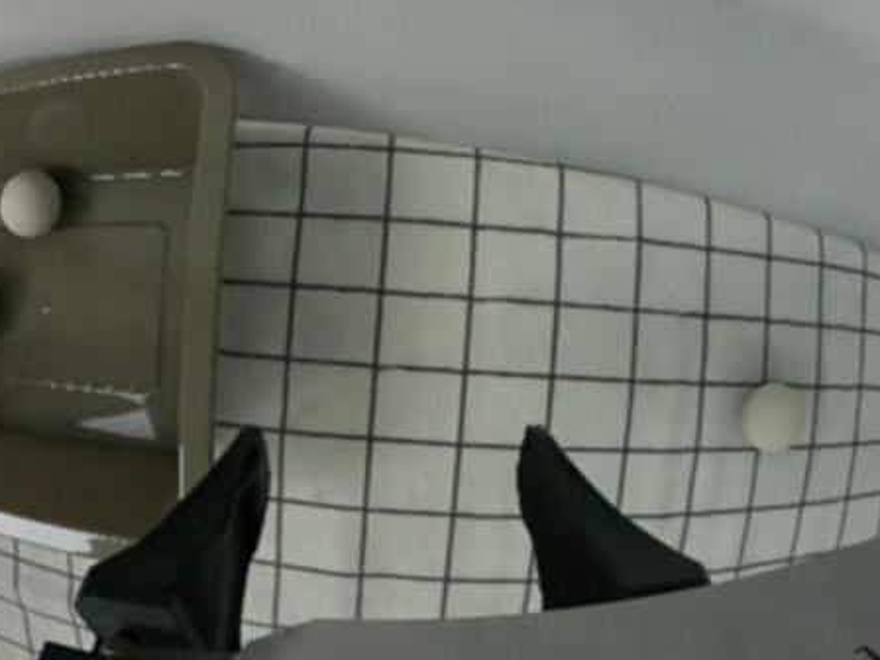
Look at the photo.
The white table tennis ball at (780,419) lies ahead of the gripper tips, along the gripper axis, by 7.3 cm.
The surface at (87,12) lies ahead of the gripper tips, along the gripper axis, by 11.2 cm.
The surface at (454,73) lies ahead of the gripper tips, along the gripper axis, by 12.9 cm.
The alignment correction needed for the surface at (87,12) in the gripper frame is 13.3 cm to the left and 13.0 cm up.
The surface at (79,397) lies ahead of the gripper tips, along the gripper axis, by 11.6 cm.
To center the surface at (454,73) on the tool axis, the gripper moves 2.5 cm to the right and 9.0 cm up.
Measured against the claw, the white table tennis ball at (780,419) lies right.
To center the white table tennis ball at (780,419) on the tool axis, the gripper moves 21.1 cm to the right and 6.3 cm down.
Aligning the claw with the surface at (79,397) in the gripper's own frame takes 19.2 cm to the left and 7.9 cm down.
